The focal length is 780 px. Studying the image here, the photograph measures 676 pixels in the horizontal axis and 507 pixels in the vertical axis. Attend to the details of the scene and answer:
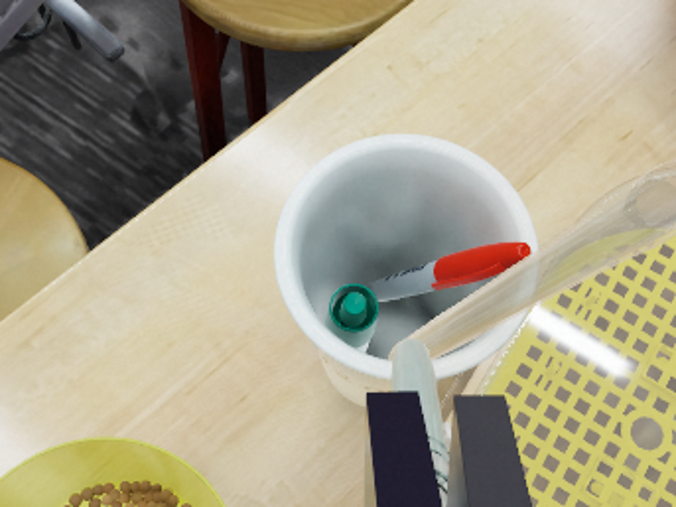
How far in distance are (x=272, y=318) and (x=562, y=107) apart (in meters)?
0.205

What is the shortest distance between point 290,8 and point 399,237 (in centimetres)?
58.0

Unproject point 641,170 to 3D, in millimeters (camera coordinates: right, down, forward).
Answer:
(169, -45, 437)

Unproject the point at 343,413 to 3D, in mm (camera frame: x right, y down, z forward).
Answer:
(3, 79, 380)

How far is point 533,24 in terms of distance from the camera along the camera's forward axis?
47.3 cm

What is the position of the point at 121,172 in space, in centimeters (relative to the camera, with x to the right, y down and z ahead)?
(-40.9, -14.8, 151.5)

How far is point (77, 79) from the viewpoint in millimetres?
1592

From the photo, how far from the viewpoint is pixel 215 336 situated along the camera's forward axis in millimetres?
394

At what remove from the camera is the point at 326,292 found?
0.350 m

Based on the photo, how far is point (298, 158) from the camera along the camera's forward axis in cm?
43.4

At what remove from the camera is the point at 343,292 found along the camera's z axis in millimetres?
268

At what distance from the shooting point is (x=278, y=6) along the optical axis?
859 mm

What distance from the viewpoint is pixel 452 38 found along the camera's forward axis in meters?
0.467

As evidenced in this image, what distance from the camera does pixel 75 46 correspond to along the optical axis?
160.7 cm
